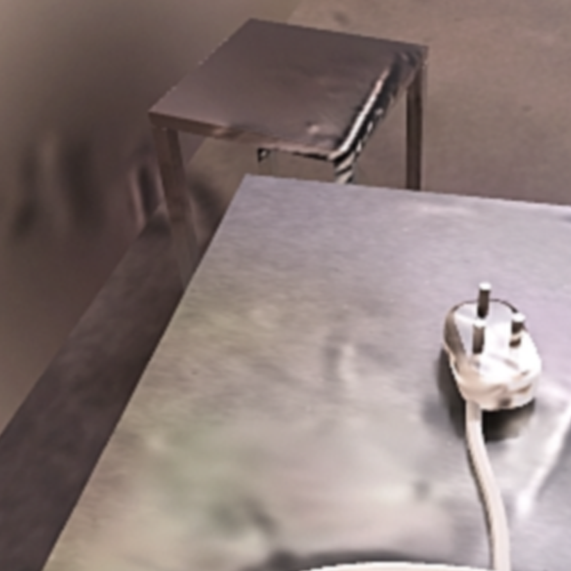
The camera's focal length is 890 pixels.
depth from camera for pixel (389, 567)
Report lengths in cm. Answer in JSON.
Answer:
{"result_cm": 38.9}
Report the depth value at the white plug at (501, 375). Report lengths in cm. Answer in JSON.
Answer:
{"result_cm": 44.2}
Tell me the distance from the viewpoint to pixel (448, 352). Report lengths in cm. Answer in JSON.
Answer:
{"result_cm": 47.6}
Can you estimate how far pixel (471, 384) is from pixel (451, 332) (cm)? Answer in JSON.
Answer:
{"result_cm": 3.5}
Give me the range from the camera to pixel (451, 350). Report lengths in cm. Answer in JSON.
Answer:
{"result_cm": 46.9}
